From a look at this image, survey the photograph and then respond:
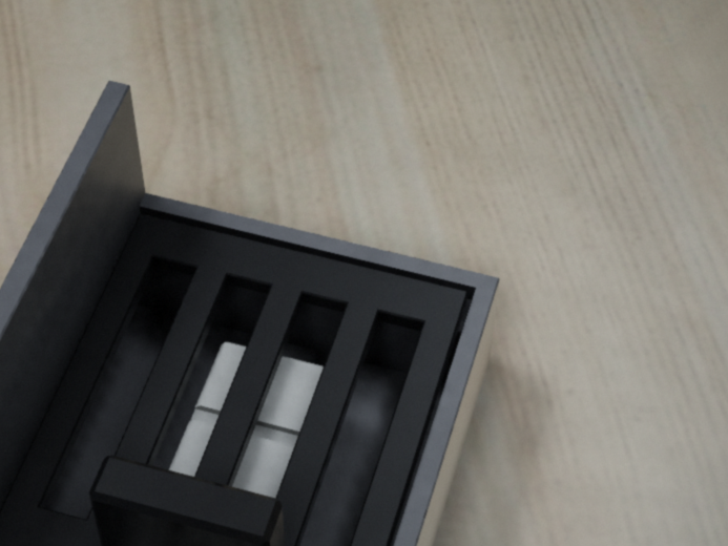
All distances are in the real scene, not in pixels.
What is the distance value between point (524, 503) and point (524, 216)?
65 millimetres

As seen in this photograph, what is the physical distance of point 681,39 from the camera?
0.379 m

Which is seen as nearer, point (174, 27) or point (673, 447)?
point (673, 447)

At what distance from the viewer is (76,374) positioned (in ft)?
0.970

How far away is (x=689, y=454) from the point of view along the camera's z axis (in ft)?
1.038

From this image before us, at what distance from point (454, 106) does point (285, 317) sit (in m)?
0.083

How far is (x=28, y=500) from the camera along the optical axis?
0.281 meters

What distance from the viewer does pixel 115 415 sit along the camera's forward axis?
12.40 inches

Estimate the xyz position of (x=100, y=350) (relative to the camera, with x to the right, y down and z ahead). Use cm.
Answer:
(-4.5, 1.3, 29.9)

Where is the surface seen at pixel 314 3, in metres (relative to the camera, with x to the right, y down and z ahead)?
(-0.011, -0.060, 0.385)

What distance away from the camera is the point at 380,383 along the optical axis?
12.58 inches

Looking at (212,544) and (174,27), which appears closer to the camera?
(212,544)

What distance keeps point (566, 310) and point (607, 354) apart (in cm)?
1.2

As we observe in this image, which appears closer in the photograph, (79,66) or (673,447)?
(673,447)

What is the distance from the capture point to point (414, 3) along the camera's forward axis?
0.385m

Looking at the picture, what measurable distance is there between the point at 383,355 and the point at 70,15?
0.118 meters

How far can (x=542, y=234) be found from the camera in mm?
346
